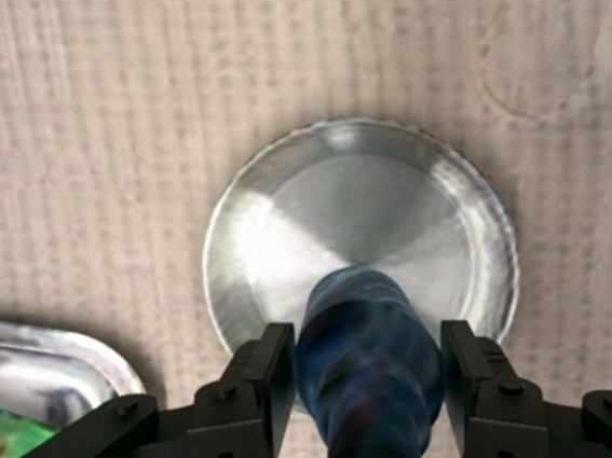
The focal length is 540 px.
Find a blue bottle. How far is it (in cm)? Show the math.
Pixel: (336, 344)
Edges: (294, 350), (445, 367)
Size in the image = √((445 - 294)² + (367 - 350)²) = 152 px
Physical size ≈ 3.9 cm
Depth = focal length · physical size / size in the image = 540 · 3.9 / 152 = 13.9 cm
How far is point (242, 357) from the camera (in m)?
0.139
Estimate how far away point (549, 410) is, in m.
0.109
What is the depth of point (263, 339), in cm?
13.8
